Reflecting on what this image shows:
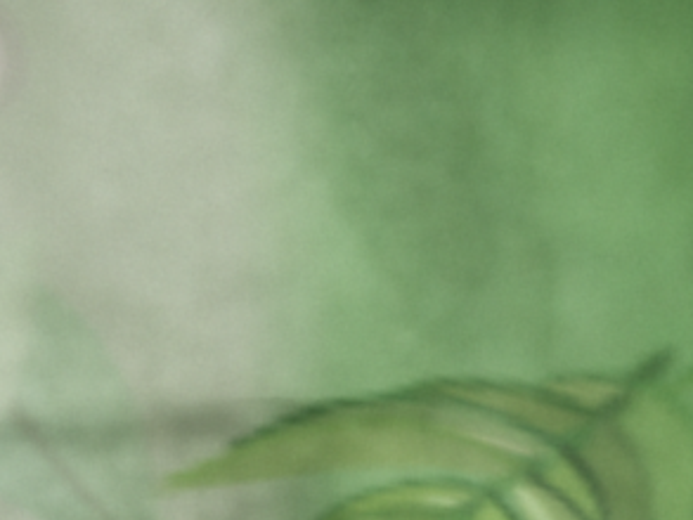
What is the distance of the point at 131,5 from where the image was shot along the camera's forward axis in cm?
10.8

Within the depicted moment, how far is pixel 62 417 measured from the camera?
0.461 ft

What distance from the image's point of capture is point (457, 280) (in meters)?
0.125

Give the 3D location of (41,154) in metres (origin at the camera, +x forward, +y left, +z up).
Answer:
(0.120, 0.025, 0.009)

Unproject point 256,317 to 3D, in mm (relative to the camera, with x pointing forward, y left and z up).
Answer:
(134, 8, -5)

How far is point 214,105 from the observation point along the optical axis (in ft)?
0.378

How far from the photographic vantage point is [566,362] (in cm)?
12.9

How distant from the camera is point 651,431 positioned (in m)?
0.133

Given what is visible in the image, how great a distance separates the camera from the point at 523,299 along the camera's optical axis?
0.407 ft

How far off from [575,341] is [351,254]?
0.069ft

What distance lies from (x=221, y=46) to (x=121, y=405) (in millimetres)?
44

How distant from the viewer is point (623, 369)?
12.8cm

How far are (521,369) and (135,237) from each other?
0.121 ft

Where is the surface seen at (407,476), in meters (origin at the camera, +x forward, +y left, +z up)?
(0.150, -0.006, -0.022)

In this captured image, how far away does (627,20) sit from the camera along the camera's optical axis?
0.100m
